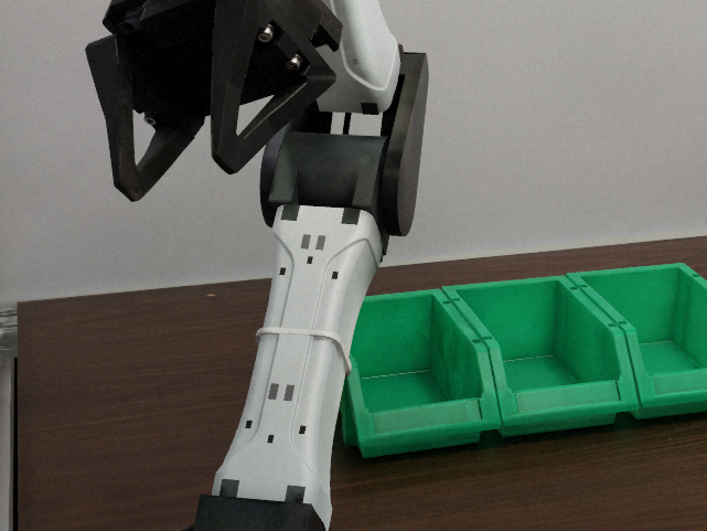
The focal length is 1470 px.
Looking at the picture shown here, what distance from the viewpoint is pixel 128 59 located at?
691 millimetres

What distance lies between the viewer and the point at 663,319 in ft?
4.603

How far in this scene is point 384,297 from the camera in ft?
4.360

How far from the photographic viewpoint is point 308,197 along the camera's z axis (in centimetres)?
92.8

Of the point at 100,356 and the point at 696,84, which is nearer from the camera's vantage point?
the point at 100,356

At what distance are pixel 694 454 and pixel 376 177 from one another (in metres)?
0.450

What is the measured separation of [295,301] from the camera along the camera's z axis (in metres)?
0.883

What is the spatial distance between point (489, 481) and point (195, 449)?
0.248 meters

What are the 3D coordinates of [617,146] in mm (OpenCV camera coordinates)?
(302, -137, 1680)

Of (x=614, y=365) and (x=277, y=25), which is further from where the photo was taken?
(x=614, y=365)

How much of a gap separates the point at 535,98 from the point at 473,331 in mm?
467

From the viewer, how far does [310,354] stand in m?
0.866

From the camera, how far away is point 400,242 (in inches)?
65.53

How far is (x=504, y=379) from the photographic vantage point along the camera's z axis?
1213 millimetres

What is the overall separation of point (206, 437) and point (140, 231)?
0.401 meters

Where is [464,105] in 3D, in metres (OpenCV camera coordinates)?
(0.123, -0.177, 1.624)

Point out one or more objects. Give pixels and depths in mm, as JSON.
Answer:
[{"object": "green bin", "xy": [698, 353], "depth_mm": 1357}]

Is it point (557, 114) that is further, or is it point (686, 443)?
point (557, 114)
